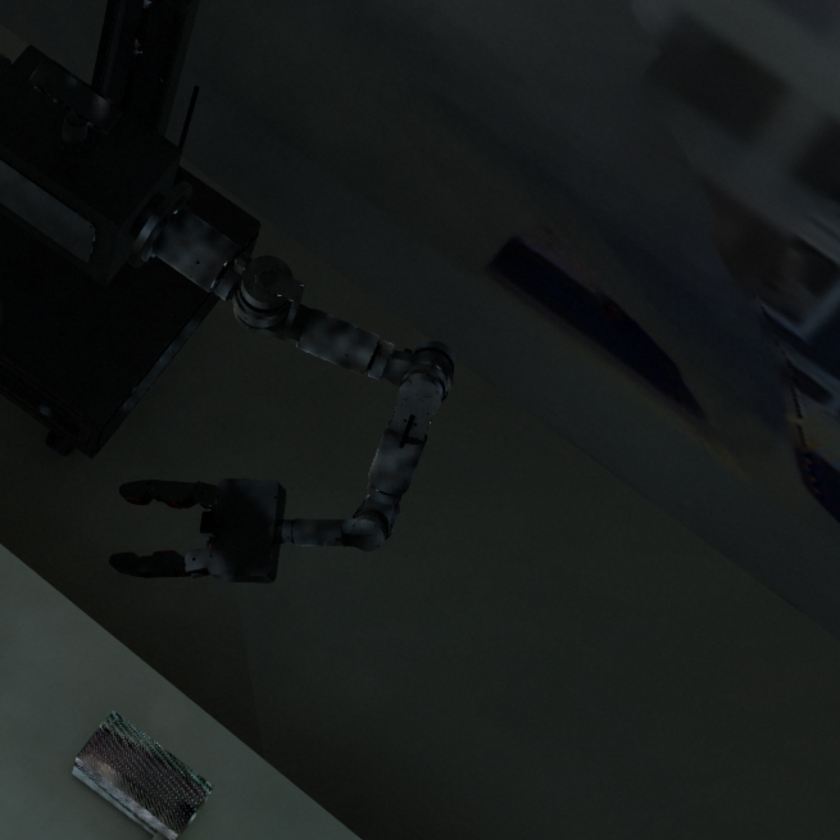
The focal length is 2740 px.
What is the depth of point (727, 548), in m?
5.415
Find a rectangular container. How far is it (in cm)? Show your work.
Position in the image: (153, 788)
Edges: (89, 739), (193, 818)
Apparent size = √((193 − 89)² + (818 − 739)²) = 131 px
True size ≈ 20.3 cm
Distance from the camera = focal length × true size ÷ apparent size = 2740 × 20.3 ÷ 131 = 424.6 cm
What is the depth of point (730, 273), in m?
4.651
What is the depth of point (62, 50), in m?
5.602
